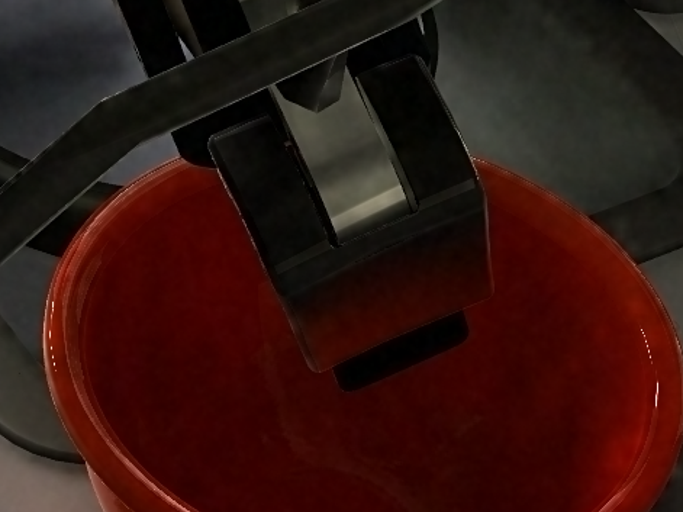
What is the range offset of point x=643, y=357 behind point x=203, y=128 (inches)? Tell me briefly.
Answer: The gap is 4.8 inches.
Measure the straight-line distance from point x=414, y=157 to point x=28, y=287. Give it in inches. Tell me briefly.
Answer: Just about 11.9 inches.
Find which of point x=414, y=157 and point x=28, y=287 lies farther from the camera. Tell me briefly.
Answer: Point x=28, y=287, by depth.
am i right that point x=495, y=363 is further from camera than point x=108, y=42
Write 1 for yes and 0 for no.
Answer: 0
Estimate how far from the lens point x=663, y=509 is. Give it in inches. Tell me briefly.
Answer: About 22.0 inches from the camera.
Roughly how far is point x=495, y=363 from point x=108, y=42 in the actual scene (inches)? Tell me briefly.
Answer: ~8.6 inches
